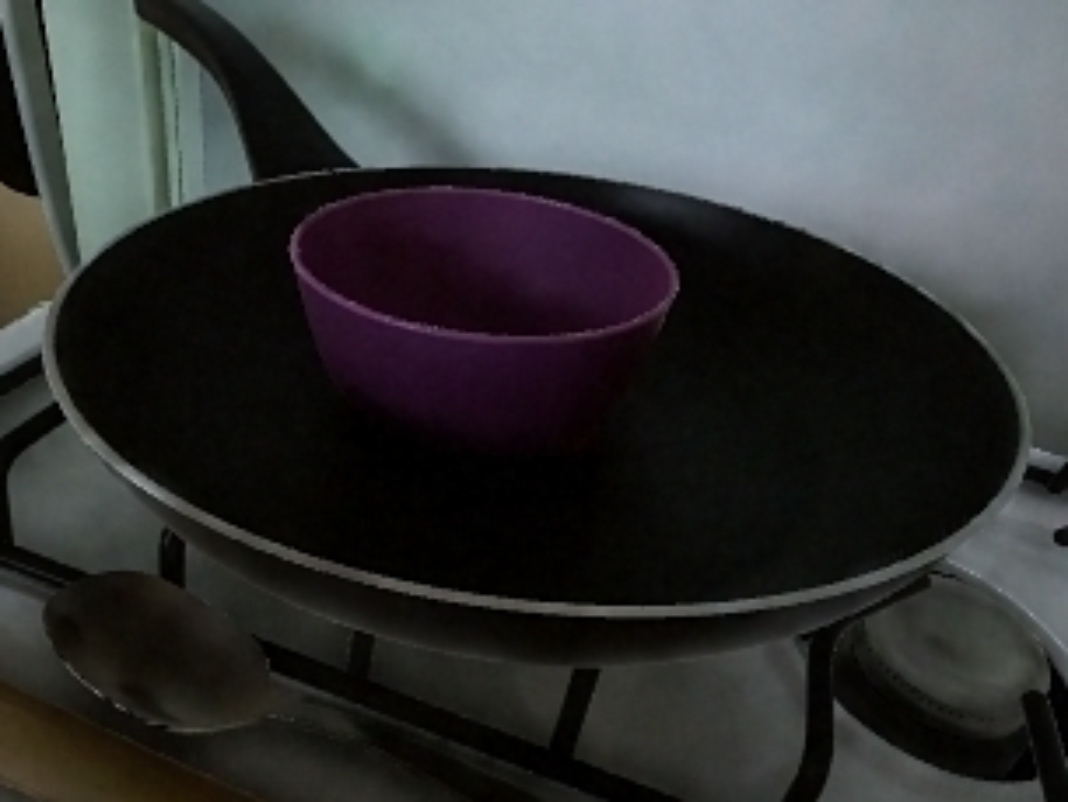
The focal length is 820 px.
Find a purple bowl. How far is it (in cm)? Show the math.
Position in the image: (491, 369)
Endpoints: (309, 320), (665, 320)
Span in the image = 665 - 309 = 356 px
Actual span: about 10.0 cm
Distance = focal length * actual span / span in the image = 820 * 10.0 / 356 = 23.0 cm
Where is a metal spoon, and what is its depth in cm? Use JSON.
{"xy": [218, 674], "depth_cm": 21.0}
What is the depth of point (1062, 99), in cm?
37.8
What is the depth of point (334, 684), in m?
0.22
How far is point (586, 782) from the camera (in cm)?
20.6
